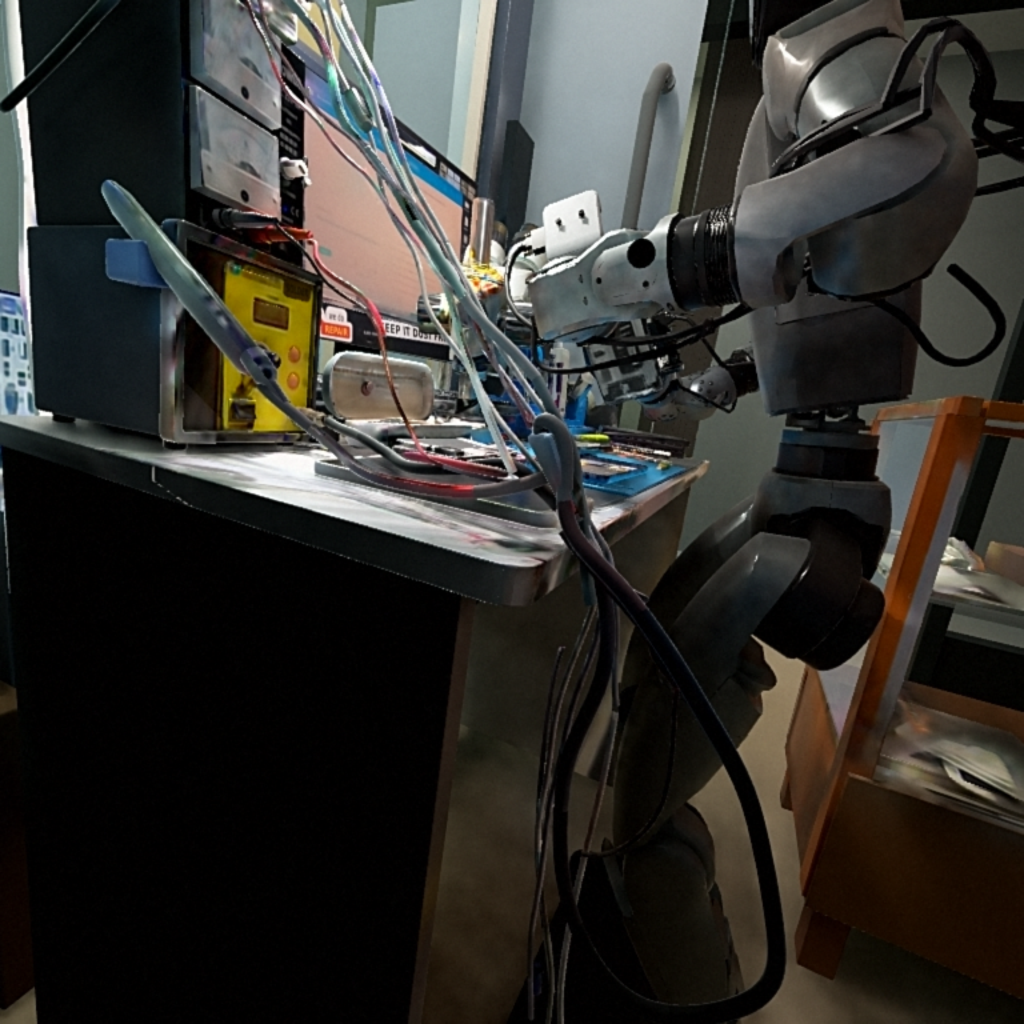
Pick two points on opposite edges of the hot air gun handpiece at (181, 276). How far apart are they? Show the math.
Physical size ≈ 15.8 cm
Edges: (104, 182), (284, 402)
Size in pixels = √((284 - 104)² + (402 - 182)²) = 284 px
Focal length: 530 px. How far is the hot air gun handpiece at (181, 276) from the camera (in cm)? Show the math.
Depth = focal length · physical size / size in pixels = 530 · 15.8 / 284 = 29.5 cm
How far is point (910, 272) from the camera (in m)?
0.283
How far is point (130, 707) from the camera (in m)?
0.364
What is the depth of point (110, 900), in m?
0.413
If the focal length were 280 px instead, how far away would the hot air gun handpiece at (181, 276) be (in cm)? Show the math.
Depth = focal length · physical size / size in pixels = 280 · 15.8 / 284 = 15.6 cm
